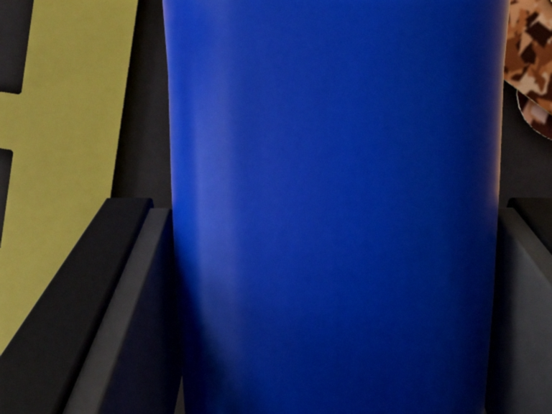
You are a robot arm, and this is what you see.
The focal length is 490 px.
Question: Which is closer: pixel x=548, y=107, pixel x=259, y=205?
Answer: pixel x=259, y=205

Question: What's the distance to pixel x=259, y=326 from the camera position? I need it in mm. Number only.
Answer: 57

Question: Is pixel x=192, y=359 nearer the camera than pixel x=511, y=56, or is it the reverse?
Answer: pixel x=192, y=359

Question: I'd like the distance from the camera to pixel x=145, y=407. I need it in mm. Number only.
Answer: 56

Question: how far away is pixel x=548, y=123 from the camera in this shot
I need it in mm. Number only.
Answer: 120

